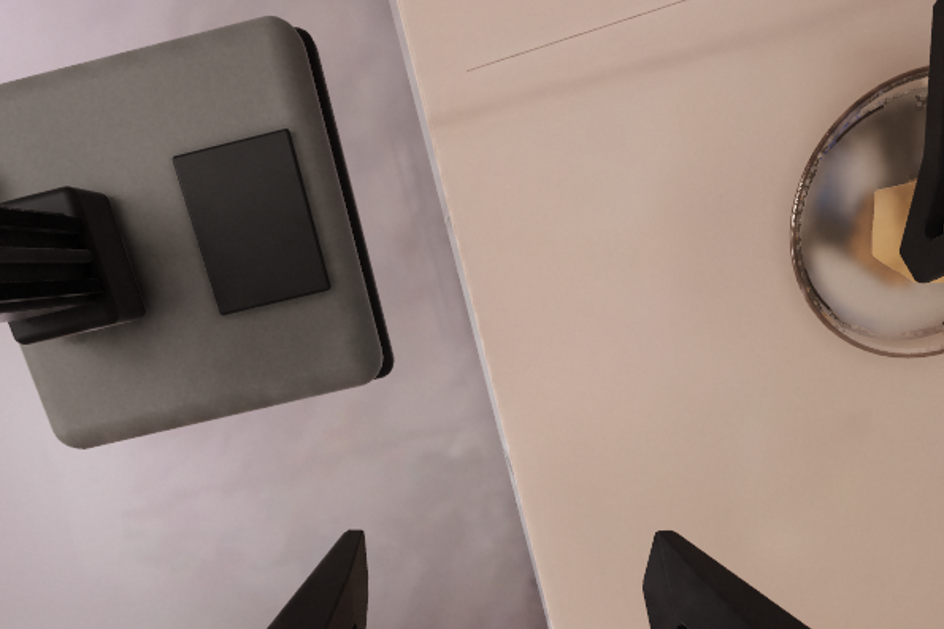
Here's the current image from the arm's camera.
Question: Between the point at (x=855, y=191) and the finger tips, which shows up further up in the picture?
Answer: the point at (x=855, y=191)

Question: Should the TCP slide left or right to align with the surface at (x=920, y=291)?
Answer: right

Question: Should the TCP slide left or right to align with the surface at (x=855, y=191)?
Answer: right

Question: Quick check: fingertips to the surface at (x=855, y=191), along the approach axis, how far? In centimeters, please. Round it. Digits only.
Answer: 16

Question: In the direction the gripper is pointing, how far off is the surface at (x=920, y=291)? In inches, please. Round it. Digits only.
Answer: 6

